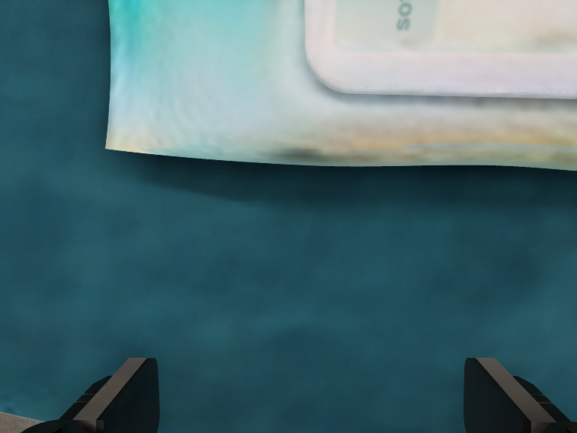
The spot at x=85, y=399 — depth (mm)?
122 millimetres.

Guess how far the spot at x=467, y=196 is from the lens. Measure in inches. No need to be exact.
6 inches.

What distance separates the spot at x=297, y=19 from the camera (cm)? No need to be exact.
12 centimetres.

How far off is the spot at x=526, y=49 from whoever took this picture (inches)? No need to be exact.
4 inches.

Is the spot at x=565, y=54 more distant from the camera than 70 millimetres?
Yes.

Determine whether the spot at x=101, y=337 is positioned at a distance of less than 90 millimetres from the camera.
No.

